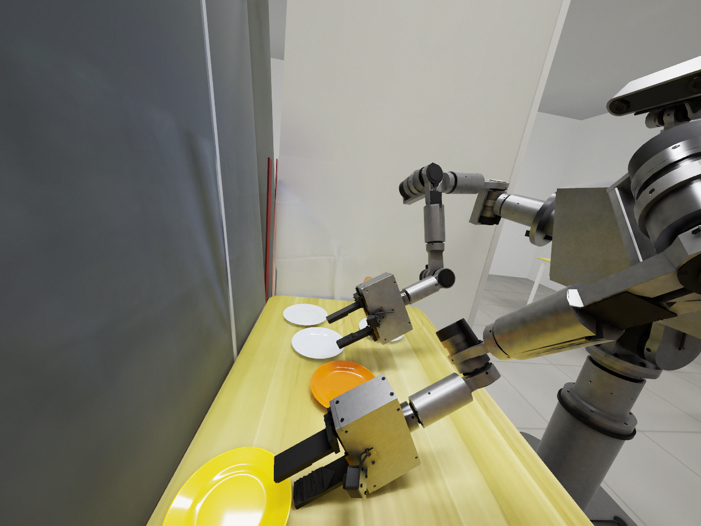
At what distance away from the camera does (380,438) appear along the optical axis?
0.309 meters

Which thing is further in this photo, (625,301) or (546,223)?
(546,223)

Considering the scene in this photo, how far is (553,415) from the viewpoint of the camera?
0.667 meters

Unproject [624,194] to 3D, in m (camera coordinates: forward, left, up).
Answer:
(0.234, -0.265, 0.067)

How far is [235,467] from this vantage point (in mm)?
349

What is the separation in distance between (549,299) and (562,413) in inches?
25.60

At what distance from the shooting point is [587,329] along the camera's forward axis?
0.203 meters

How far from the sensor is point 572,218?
0.571 m

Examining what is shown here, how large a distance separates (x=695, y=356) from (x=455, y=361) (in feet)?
1.869

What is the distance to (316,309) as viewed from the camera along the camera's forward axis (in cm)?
84.7

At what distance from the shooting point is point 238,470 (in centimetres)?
34.7

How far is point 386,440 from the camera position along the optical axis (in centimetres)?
31.4

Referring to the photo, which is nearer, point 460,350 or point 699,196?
point 699,196

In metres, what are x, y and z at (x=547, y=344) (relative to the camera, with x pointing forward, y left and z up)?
(0.238, -0.194, -0.080)

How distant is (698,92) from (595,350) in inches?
20.37

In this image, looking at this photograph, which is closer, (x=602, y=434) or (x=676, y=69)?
(x=676, y=69)

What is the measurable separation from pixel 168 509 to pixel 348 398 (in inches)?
9.72

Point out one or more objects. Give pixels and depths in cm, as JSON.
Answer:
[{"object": "white plate", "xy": [319, 337], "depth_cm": 69.2}]
